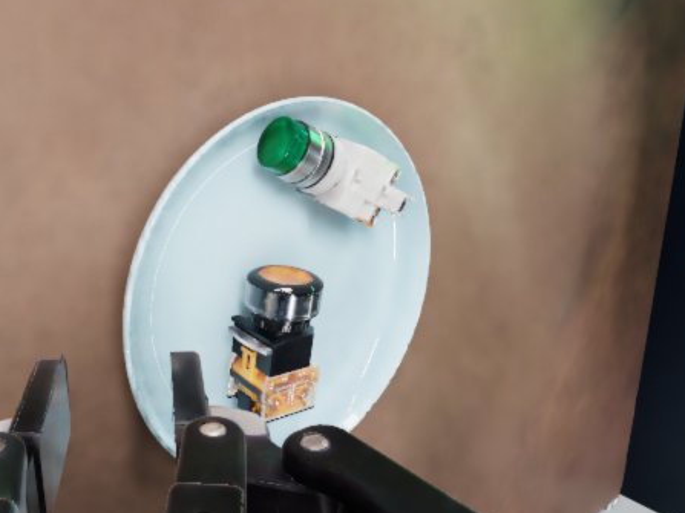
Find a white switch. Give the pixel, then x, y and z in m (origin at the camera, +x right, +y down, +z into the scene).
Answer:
(337,181), at (-0.005, -0.033, 0.288)

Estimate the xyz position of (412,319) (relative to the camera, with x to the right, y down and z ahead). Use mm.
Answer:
(34, 35, 367)

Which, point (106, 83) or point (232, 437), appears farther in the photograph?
point (106, 83)

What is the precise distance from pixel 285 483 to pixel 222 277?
183 mm

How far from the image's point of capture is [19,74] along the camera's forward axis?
0.203m

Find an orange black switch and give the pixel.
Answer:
(272,383)

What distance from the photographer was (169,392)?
0.278 m

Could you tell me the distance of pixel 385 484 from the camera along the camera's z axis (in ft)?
0.345

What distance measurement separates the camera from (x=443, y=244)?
1.337ft

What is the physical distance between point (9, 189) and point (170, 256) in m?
0.075

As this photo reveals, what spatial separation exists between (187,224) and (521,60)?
0.250 meters

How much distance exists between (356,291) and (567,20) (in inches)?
9.02

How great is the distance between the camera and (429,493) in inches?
4.09

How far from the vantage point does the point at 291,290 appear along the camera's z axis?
0.903 feet

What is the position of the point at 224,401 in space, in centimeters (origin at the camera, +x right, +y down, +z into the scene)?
(-5.9, 7.2, 30.6)

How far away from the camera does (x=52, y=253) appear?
227mm

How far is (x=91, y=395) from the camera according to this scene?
25.4cm
